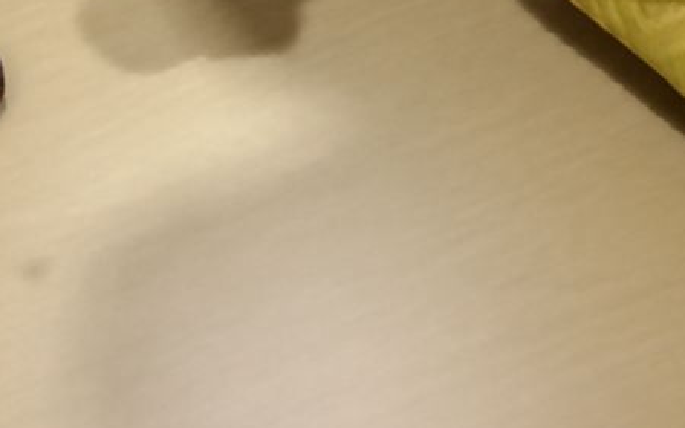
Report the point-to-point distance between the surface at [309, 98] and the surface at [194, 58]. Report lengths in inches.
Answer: 2.2 inches
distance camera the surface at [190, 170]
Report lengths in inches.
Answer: 32.1 inches
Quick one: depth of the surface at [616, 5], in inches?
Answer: 31.8 inches
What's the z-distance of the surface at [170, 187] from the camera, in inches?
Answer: 31.9 inches
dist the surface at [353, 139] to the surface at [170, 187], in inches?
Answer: 3.0 inches
